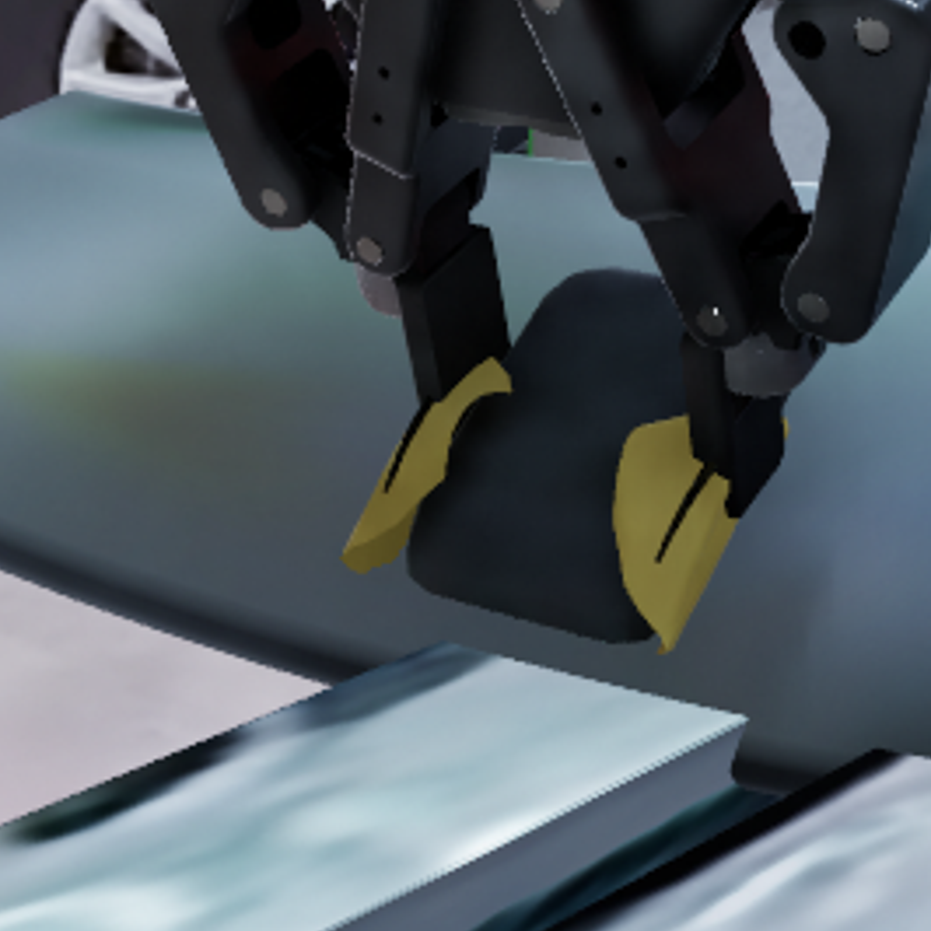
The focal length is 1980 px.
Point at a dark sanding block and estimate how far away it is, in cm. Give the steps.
Location: (600, 453)
Edge pixels: (448, 394), (731, 535)
Span in pixels = sqrt((731 - 448)**2 + (535 - 394)**2) = 316 px
Physical span ~ 5.6 cm
Depth = focal length * physical span / span in pixels = 1980 * 5.6 / 316 = 35.1 cm
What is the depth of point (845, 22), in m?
0.27
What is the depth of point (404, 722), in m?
0.32
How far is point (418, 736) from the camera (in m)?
0.32
